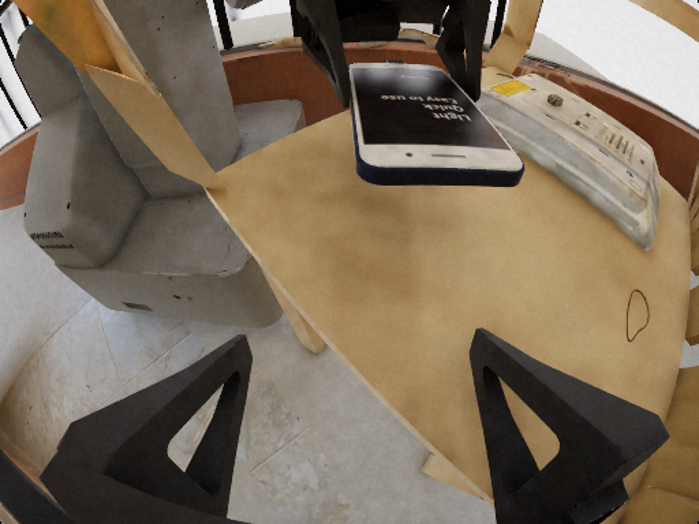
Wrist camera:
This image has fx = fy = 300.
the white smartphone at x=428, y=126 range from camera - 125 millimeters
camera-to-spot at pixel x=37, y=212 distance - 313 millimeters
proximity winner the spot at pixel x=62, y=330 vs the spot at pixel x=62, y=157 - the spot at pixel x=62, y=157
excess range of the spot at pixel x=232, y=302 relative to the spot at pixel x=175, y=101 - 120 millimeters
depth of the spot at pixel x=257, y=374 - 542 millimeters
